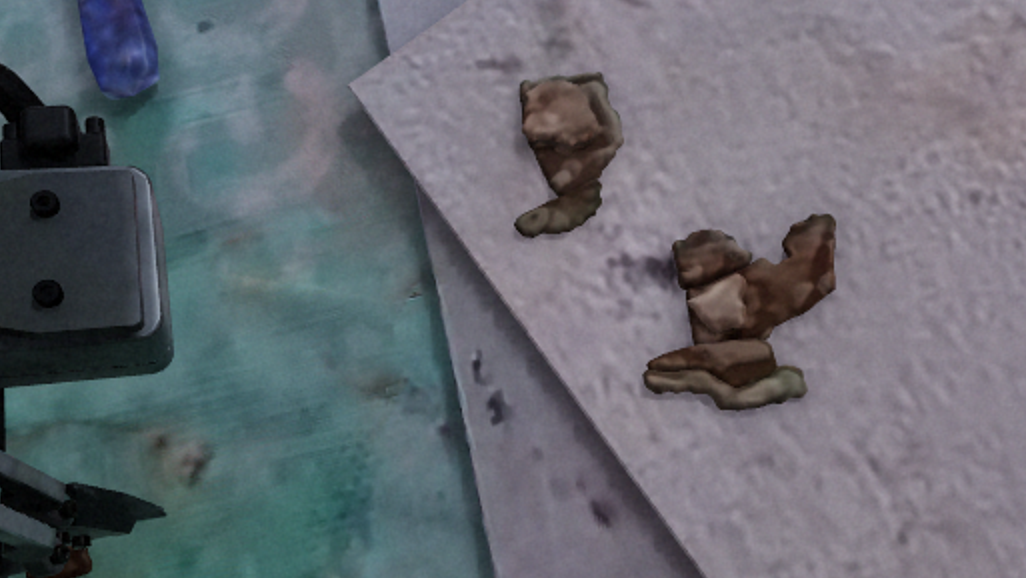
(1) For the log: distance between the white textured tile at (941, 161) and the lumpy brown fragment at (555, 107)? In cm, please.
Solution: ~13.7 cm
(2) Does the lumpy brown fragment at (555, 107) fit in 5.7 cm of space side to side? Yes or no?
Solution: yes
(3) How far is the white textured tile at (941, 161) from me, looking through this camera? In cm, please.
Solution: ~35.8 cm
